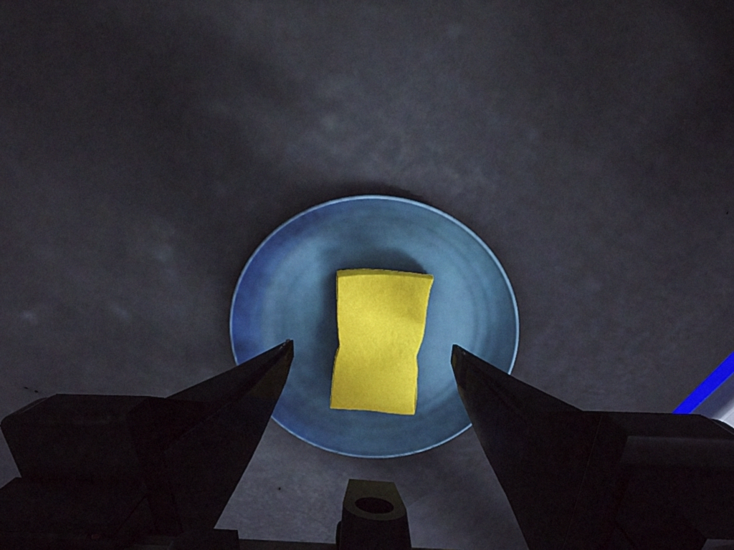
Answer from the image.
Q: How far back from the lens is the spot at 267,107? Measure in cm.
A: approx. 15.6 centimetres
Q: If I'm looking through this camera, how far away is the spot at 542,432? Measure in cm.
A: approx. 6.8 centimetres
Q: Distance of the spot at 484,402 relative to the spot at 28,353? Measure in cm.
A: approx. 35.4 centimetres
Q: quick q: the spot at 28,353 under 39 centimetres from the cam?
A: yes
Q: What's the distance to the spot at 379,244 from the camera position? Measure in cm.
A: approx. 17.2 centimetres
